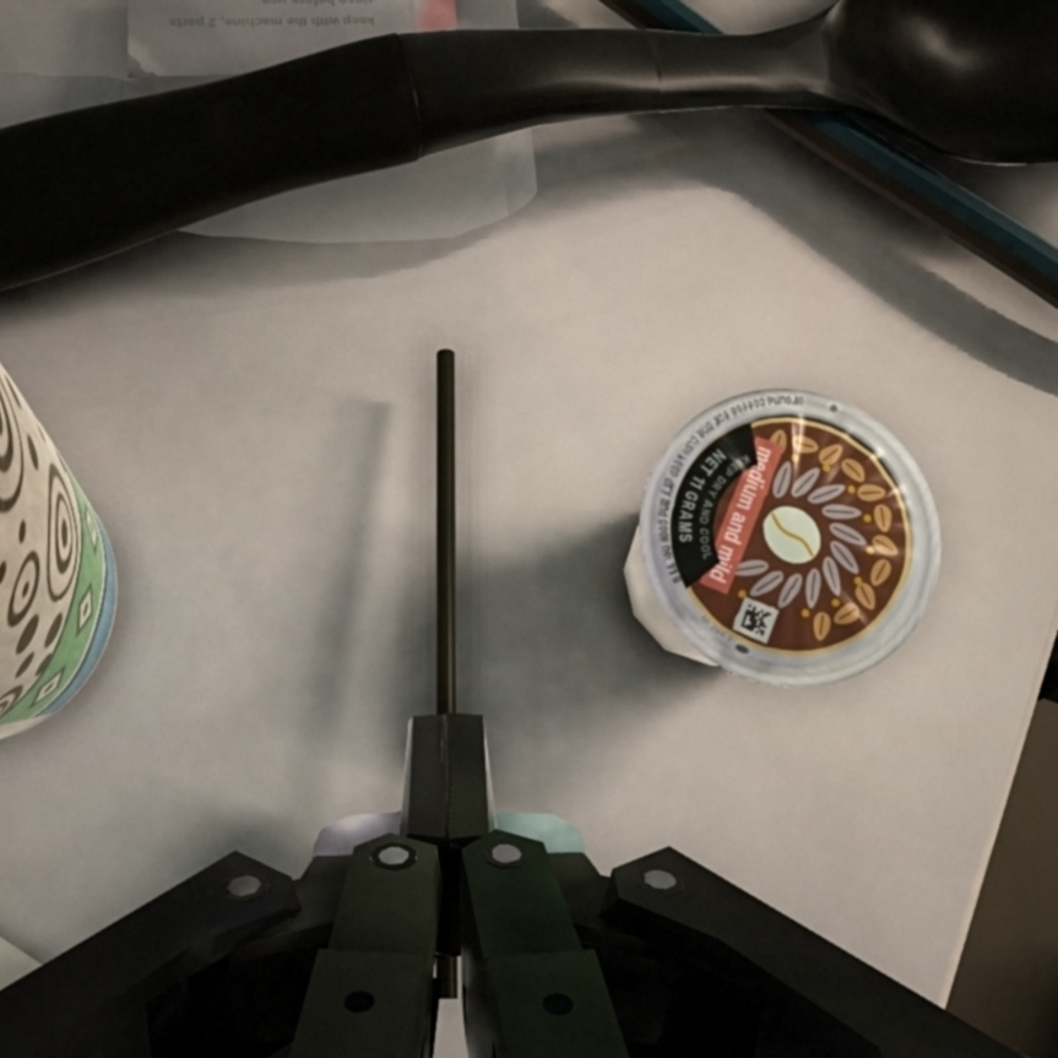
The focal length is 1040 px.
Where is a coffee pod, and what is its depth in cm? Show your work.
Position in the image: (758, 553)
Edge pixels: (644, 489), (935, 586)
Size in the image = √((935 − 644)² + (586 − 489)²) = 307 px
Actual size ≈ 5.0 cm
Distance = focal length × actual size ÷ size in the image = 1040 × 5.0 ÷ 307 = 16.9 cm
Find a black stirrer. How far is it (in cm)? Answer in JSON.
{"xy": [441, 402], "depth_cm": 20.0}
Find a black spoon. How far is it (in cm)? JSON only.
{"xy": [38, 210], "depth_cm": 19.6}
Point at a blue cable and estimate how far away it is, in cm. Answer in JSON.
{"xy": [818, 129], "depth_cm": 21.2}
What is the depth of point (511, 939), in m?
0.12
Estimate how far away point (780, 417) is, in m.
0.17
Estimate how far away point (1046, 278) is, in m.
0.21
